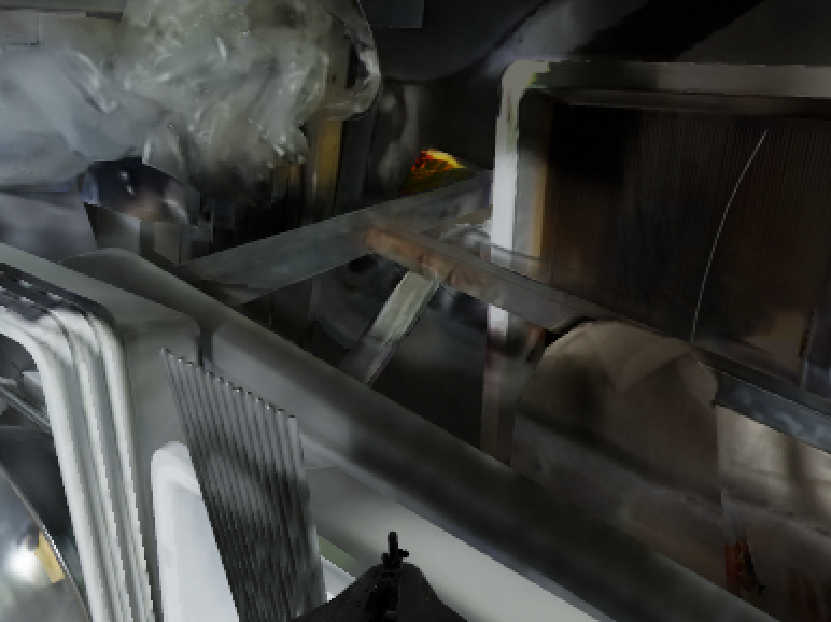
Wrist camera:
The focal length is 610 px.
how much do we shift the wrist sideways to center the fingers on the metal skewers at (289, 590)
A rough figure will do. Tell me briefly.
Probably 4 centimeters left.

Would a 11 centimeters advance of the TCP along its approach vector fall short of the metal skewers at (289, 590)? Answer yes or no.
no

Wrist camera view: which way, up or down, to aim the gripper at the metal skewers at (289, 590)? Tell me briefly.
The answer is down.

